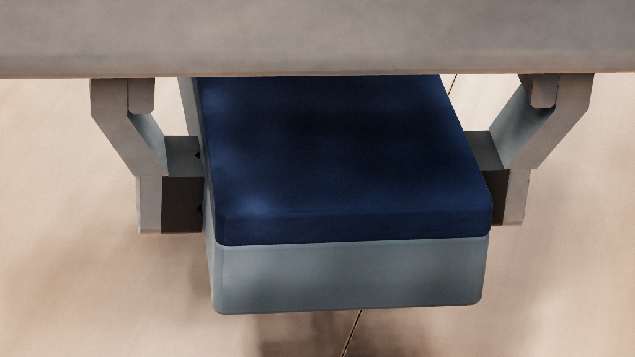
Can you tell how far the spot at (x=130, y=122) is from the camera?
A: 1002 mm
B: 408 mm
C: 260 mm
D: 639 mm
B
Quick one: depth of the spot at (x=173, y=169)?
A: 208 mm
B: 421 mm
B
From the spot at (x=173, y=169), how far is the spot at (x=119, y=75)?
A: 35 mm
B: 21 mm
A
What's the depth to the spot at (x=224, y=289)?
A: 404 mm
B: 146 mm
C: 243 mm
A
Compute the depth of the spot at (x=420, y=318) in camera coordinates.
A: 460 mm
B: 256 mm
A
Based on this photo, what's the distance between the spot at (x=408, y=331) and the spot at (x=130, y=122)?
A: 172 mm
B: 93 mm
B
